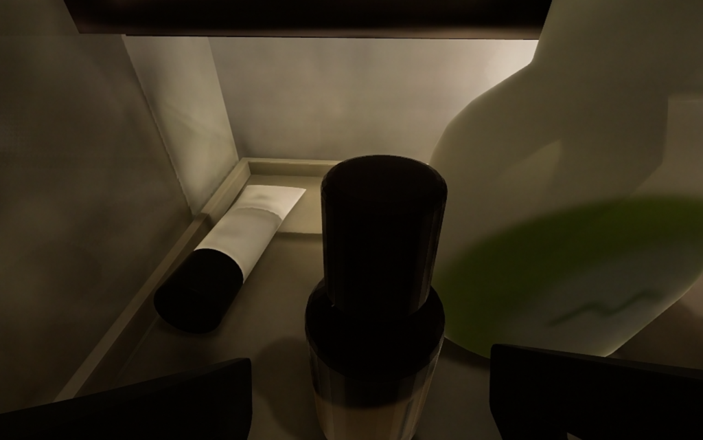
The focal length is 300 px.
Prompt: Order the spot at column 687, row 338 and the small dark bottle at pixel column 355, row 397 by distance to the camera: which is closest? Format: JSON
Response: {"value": "small dark bottle at pixel column 355, row 397"}

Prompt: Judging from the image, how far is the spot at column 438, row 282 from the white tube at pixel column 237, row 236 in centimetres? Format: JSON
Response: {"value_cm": 8.3}

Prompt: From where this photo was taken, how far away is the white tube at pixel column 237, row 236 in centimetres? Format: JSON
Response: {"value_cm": 12.8}

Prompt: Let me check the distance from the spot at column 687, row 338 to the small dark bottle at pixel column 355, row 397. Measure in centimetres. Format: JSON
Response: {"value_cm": 13.5}

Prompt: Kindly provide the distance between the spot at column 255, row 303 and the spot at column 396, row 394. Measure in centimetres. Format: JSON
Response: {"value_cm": 8.1}

